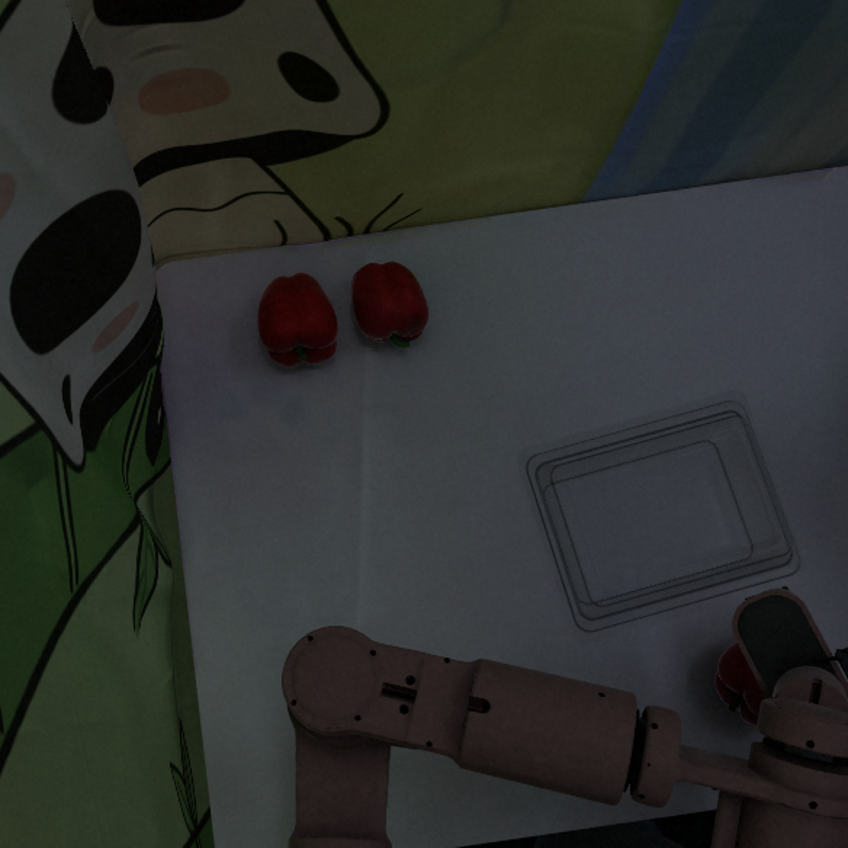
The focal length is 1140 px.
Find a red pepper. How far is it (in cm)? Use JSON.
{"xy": [385, 292], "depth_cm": 108.1}
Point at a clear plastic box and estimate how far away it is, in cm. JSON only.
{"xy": [702, 490], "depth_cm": 102.2}
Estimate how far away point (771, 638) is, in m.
0.80
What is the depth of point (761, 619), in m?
0.80
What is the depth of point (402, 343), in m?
1.11
